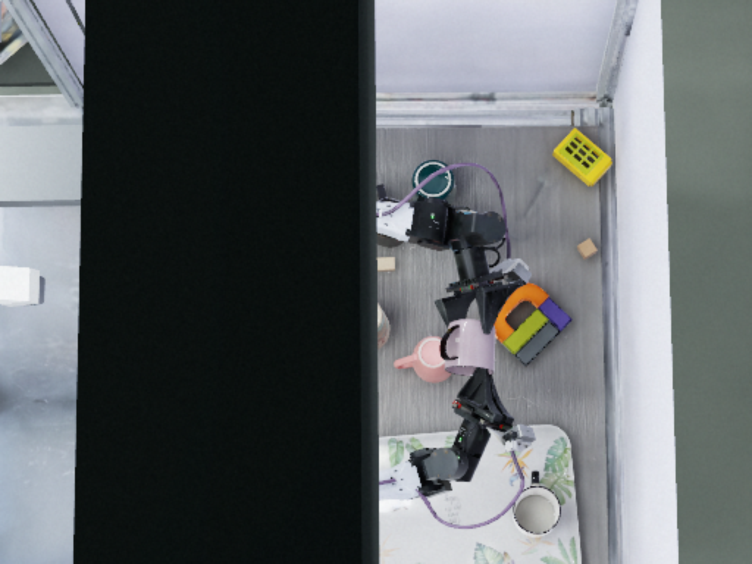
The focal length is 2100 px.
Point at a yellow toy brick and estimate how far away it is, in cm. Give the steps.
Location: (585, 175)
Opposite edges: (562, 140), (602, 174)
Apparent size = sqrt((602 - 562)^2 + (174 - 140)^2) = 52 px
True size ≈ 10.2 cm
Depth = focal length * true size / apparent size = 2100 * 10.2 / 52 = 411.9 cm
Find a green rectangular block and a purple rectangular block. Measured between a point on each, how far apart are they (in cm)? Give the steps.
Green rectangular block: pixel (516, 337), depth ≈ 405.4 cm
Purple rectangular block: pixel (552, 315), depth ≈ 406.1 cm
Gap across the image ≈ 8.3 cm
Depth gap = 406.1 - 405.4 = 0.7 cm
Total distance = sqrt(gap across the image^2 + depth gap^2) = sqrt(8.3^2 + 0.7^2) = 8.3 cm
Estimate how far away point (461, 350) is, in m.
3.731
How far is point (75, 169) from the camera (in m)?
2.247
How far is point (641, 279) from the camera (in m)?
3.628
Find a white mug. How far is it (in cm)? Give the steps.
Location: (539, 505)
Opposite edges: (524, 534), (549, 489)
Apparent size = sqrt((549 - 524)^2 + (534 - 489)^2) = 51 px
True size ≈ 9.6 cm
Depth = focal length * true size / apparent size = 2100 * 9.6 / 51 = 395.3 cm
